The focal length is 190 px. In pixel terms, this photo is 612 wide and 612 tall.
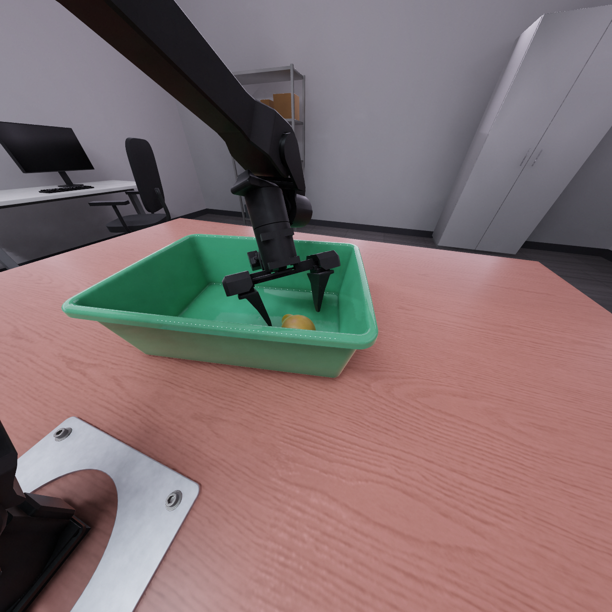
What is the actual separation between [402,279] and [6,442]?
0.66m

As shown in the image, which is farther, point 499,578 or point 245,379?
point 245,379

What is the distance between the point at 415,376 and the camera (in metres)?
0.31

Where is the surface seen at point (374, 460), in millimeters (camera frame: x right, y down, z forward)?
(82, 185, 224)

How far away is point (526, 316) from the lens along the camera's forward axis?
42.9cm

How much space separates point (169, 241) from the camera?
0.77 m

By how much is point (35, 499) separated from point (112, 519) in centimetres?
6.6

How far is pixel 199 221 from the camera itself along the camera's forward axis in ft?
3.28

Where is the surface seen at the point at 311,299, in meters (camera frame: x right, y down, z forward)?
(0.012, -0.017, 0.465)

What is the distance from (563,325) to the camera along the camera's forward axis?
0.41 meters

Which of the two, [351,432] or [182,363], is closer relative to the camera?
[351,432]

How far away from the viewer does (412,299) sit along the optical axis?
18.70 inches

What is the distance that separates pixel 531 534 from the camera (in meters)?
0.18

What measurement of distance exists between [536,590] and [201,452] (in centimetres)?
33.5

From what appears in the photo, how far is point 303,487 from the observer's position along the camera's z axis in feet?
0.67

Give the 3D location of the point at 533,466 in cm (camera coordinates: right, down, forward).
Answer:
(26.8, 18.9, 22.1)

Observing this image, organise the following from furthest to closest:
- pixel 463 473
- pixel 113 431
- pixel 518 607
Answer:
1. pixel 113 431
2. pixel 463 473
3. pixel 518 607

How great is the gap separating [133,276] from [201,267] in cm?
16.7

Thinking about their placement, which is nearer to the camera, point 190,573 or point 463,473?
point 190,573

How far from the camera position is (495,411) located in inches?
10.57

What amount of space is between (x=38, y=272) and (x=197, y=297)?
0.55 m

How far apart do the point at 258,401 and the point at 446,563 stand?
0.792ft

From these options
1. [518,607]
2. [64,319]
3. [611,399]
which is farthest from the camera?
[64,319]
